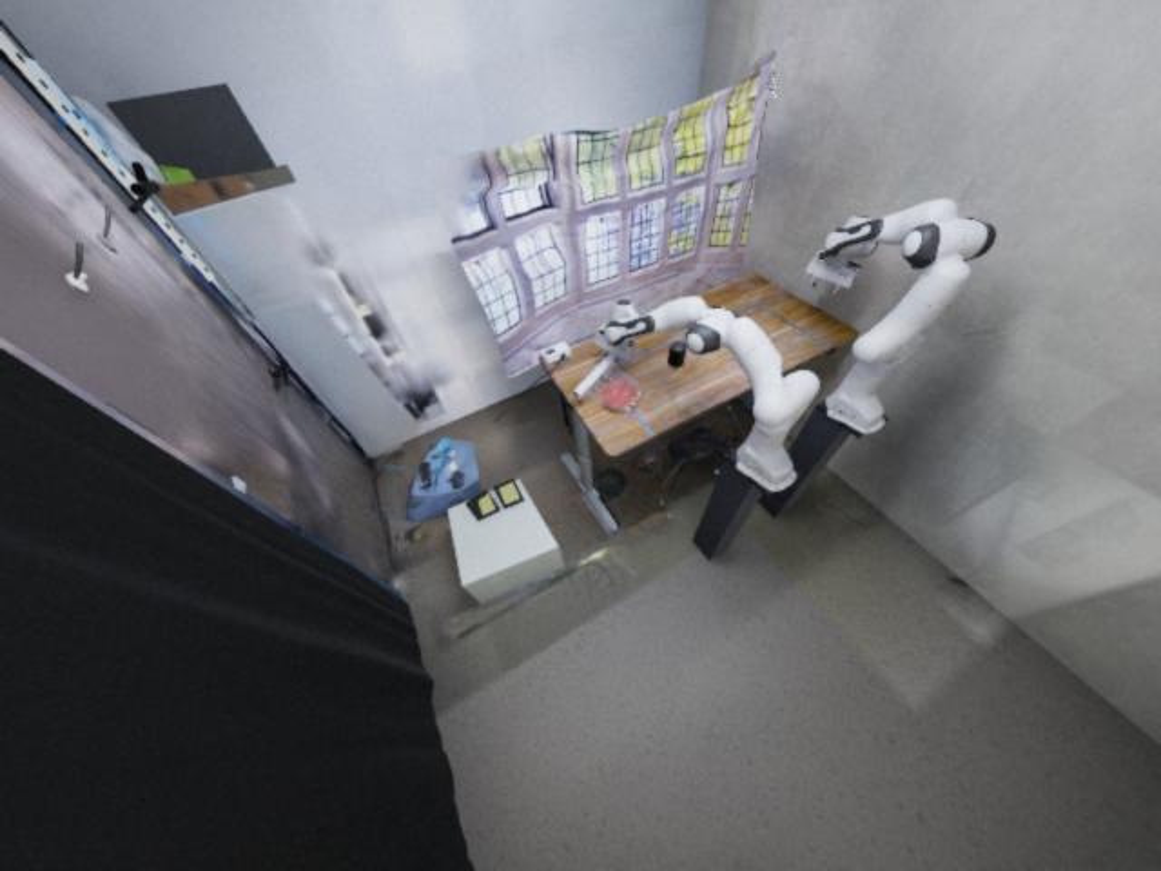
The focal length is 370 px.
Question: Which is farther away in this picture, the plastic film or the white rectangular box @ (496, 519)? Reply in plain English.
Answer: Between the white rectangular box @ (496, 519) and the plastic film, the one that lies farther from the camera is the white rectangular box.

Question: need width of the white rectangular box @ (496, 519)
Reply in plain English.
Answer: In reality, the white rectangular box @ (496, 519) is 0.47 m wide.

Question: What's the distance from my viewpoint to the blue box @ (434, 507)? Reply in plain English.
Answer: As far as I can tell, the blue box @ (434, 507) is 2.22 m from the camera.

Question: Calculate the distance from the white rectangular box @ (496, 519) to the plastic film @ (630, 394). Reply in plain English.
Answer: The distance separating the white rectangular box @ (496, 519) and the plastic film @ (630, 394) is roughly 0.99 m.

